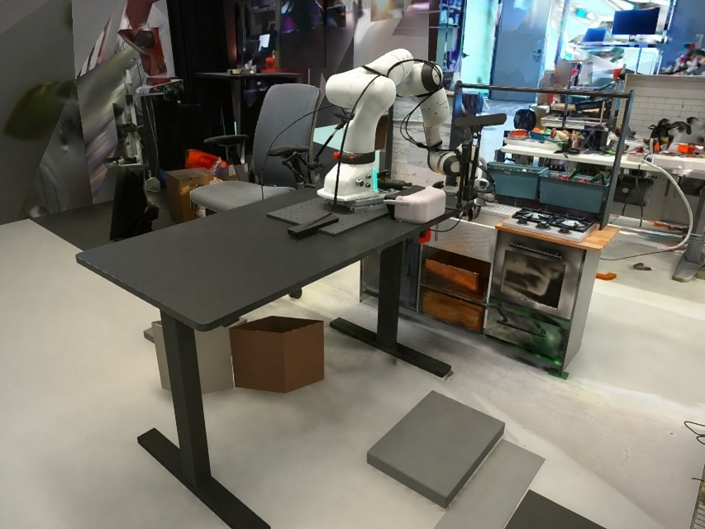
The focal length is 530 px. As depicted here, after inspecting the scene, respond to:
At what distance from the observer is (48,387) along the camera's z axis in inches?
80.86

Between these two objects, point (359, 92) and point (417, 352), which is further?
point (417, 352)

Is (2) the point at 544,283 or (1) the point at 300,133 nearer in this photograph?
(2) the point at 544,283

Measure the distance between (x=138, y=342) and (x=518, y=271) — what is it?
5.545 feet

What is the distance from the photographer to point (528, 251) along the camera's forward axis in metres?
2.07

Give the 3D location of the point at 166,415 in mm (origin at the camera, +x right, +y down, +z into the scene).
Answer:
(-685, 556, 1917)

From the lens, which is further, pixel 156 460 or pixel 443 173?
pixel 443 173

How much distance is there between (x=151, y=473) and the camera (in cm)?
166.3

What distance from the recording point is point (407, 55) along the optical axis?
6.093 ft

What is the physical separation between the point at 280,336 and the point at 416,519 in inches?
30.40

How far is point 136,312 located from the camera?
8.609 feet

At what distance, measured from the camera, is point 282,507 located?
1.55 m

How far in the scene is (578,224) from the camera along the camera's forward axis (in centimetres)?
205.0

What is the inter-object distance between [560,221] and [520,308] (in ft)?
1.26

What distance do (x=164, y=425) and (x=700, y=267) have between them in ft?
9.70

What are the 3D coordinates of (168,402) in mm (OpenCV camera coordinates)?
(-702, 527, 1982)

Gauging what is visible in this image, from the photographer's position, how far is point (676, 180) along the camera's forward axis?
2952 mm
